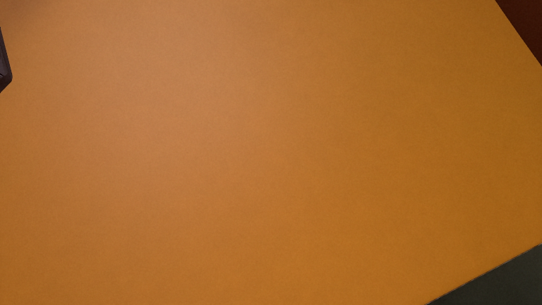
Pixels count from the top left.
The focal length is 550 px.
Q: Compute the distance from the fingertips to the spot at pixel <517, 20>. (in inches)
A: 6.6 inches, roughly.
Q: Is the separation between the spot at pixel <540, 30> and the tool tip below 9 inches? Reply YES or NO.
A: YES
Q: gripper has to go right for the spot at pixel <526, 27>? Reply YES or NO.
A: YES
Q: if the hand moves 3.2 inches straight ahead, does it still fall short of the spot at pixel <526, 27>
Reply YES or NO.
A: YES
